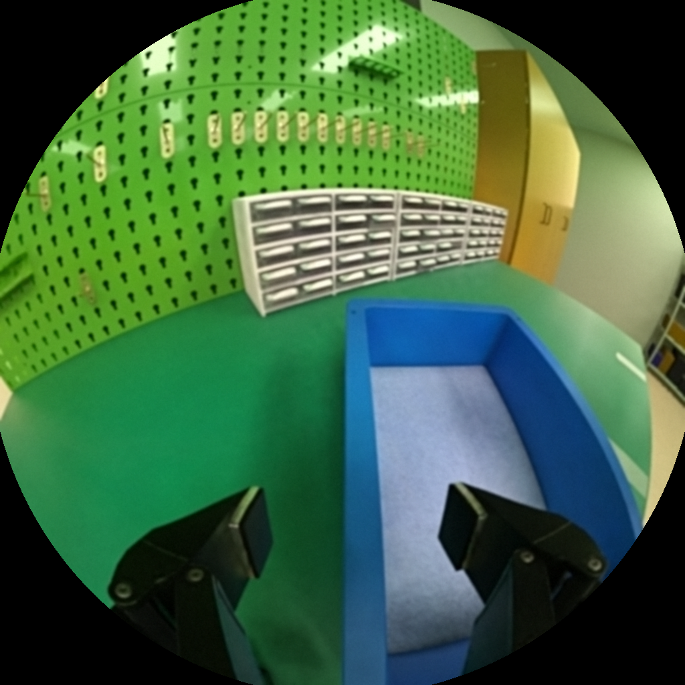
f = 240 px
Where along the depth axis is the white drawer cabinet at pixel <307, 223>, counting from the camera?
Roughly 39.5 cm

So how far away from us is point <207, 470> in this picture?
Roughly 20.8 cm

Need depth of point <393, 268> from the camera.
Roughly 57.9 cm

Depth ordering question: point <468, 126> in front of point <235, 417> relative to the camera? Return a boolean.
False

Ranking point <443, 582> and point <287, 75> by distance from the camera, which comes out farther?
Point <287, 75>

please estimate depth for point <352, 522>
Roughly 10.2 cm

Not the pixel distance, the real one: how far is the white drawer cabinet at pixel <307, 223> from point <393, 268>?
Roughly 26.4 cm

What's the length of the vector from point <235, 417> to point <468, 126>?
Roughly 118.1 cm

